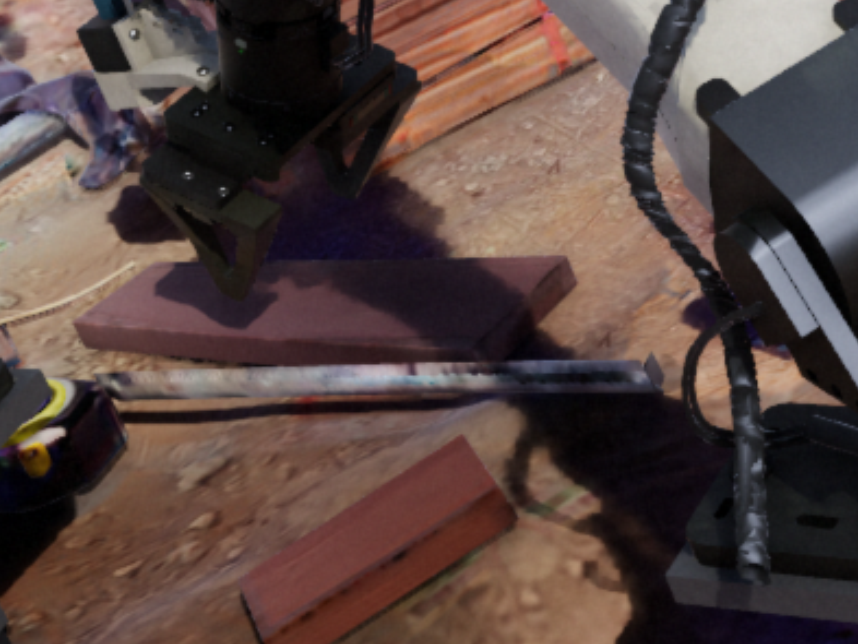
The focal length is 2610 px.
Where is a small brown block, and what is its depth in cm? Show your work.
Pixel: (415, 525)
Opposite edges: (257, 628), (492, 476)
Size in pixels = √((492 - 257)² + (628 - 476)²) = 280 px
Physical size ≈ 11.3 cm
Distance from the camera = focal length · physical size / size in pixels = 2610 · 11.3 / 280 = 105.3 cm
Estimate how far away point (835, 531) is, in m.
0.809
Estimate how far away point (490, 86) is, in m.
1.435
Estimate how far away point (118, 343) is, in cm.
135.8
